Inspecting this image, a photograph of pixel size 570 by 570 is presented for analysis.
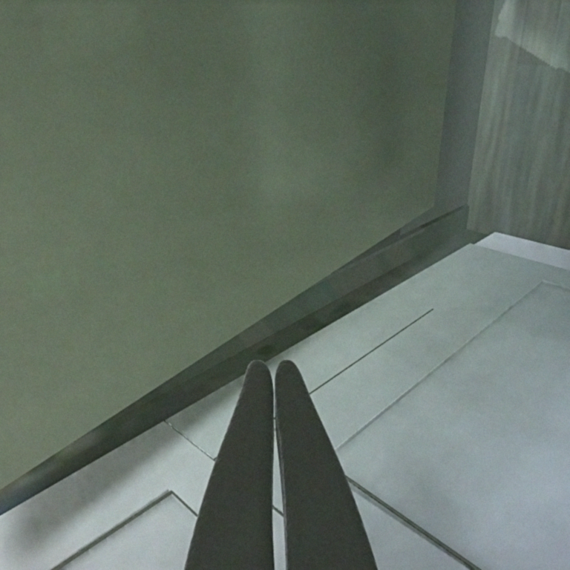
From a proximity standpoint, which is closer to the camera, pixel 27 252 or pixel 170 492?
pixel 27 252

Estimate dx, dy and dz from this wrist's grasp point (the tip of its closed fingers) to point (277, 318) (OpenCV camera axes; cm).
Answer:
(-0.6, 1.3, 48.1)

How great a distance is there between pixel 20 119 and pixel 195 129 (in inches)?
4.55

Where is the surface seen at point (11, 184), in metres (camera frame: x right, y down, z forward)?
(-0.132, -0.048, 0.263)

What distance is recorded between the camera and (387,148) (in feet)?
1.884

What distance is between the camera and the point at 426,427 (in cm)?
46.5

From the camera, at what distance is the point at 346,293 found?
28.45 inches

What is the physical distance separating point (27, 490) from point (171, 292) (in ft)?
0.692

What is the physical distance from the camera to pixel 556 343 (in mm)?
580

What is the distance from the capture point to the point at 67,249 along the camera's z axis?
296 millimetres

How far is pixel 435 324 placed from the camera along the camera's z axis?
0.611m

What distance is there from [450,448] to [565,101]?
563mm

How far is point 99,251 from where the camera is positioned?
0.314m

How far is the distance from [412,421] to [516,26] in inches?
23.98

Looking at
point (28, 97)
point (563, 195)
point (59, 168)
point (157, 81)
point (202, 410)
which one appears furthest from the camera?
point (563, 195)

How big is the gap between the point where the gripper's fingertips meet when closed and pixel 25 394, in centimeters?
20.5

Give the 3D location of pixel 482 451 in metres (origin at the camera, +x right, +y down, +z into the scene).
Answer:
(0.158, 0.134, 0.439)

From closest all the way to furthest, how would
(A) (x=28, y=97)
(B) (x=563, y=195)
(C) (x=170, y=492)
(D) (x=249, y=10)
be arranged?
(A) (x=28, y=97) < (D) (x=249, y=10) < (C) (x=170, y=492) < (B) (x=563, y=195)

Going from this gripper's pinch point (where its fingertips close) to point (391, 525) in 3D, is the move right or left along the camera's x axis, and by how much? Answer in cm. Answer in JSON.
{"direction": "right", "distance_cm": 7.5}

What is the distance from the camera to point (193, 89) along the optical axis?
0.340 meters

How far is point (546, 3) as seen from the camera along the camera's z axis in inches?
29.01

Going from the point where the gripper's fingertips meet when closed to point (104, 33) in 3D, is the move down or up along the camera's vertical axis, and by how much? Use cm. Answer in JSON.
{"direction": "up", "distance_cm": 15.6}

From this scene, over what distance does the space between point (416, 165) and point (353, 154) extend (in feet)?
0.512

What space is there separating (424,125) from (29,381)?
51.2cm

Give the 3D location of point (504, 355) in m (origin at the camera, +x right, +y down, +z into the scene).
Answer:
(0.225, 0.073, 0.560)

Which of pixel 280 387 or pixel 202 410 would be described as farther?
pixel 202 410
